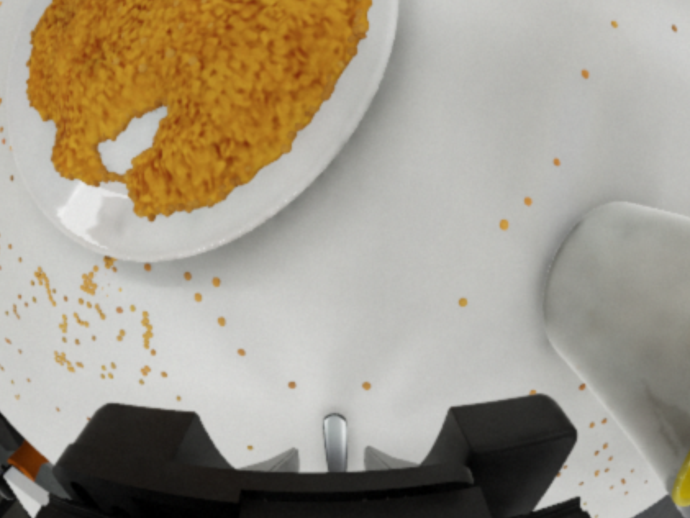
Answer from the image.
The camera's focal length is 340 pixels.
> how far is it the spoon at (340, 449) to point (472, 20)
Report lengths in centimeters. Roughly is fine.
About 20 centimeters.
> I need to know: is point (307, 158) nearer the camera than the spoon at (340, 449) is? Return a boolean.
True
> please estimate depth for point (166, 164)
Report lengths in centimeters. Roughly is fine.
12 centimeters from the camera.
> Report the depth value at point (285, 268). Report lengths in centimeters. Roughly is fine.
Approximately 14 centimeters.
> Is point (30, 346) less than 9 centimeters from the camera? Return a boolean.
False
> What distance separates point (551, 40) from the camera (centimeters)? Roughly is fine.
Depth: 10 centimeters.
